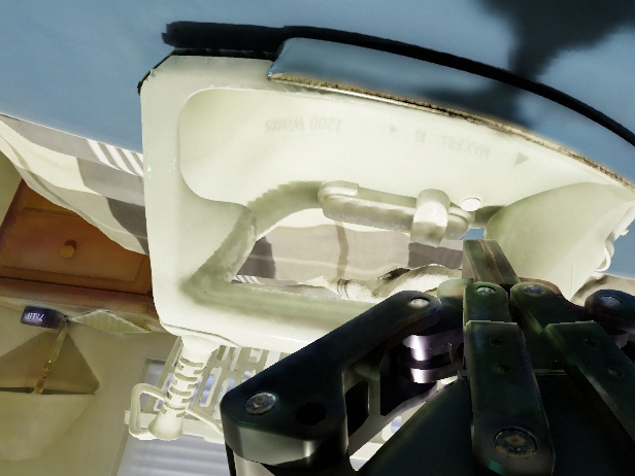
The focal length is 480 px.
Depth of the iron power cord at column 193, row 347 from the viewer?

21.1 centimetres.

Find the depth of the surface at column 188, row 165.

20.1 centimetres.

Where along the depth axis is the white iron at column 403, row 136, counting from the camera?

19.6 centimetres.

Quick one: depth of the surface at column 297, row 103?

19.7 centimetres.

Depth to the surface at column 309, row 268, please.

56.5 centimetres.

Give me the depth of the surface at column 323, row 372.

9.5 centimetres.

How far back from the lens is the surface at column 156, row 299?

20.3 centimetres.

